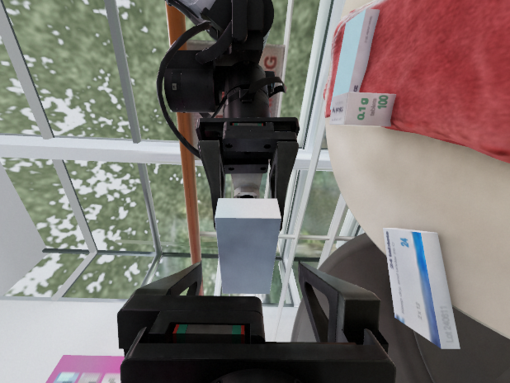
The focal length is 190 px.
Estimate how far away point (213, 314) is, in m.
0.086
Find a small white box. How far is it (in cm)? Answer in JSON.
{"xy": [359, 111], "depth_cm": 25.5}
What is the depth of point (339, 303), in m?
0.102
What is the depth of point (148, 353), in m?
0.071
